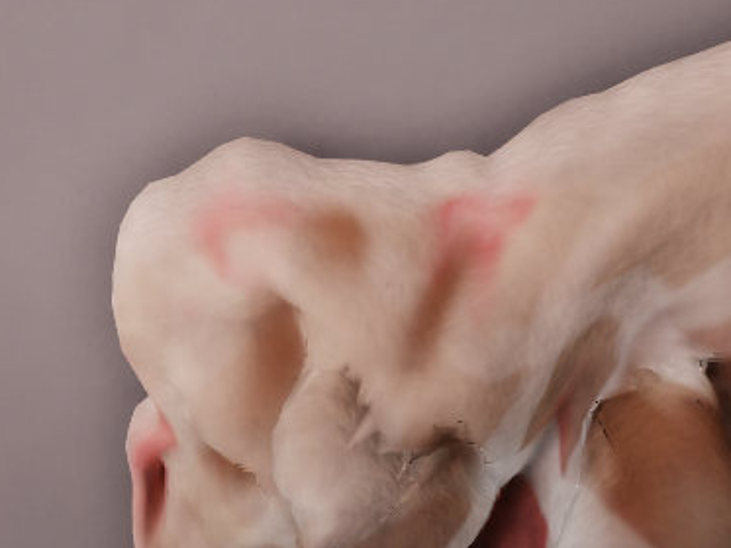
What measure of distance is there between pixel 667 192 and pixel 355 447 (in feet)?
0.123

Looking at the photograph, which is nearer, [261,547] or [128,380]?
[261,547]

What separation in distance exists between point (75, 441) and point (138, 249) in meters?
0.039

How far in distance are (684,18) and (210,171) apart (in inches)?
2.22

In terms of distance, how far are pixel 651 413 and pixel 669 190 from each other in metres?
0.021

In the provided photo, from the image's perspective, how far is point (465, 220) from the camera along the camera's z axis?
0.106m

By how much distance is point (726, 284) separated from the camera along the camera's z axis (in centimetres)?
10.2

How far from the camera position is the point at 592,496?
3.82 inches

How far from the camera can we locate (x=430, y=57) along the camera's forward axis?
122mm

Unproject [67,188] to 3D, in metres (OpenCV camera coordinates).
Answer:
(-0.036, -0.010, 0.127)

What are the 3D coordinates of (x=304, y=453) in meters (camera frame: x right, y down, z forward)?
(-0.005, 0.015, 0.091)

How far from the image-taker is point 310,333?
10.1 cm

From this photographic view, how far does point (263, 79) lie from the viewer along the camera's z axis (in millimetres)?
123

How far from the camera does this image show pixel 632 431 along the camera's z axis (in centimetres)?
9.8

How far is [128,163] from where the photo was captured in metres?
0.126

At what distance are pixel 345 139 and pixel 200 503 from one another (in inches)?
1.76

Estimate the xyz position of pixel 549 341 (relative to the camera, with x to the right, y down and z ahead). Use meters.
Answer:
(0.017, 0.006, 0.098)

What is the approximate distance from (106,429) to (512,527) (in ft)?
0.178

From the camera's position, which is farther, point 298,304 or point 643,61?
point 643,61

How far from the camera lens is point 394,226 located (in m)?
0.104
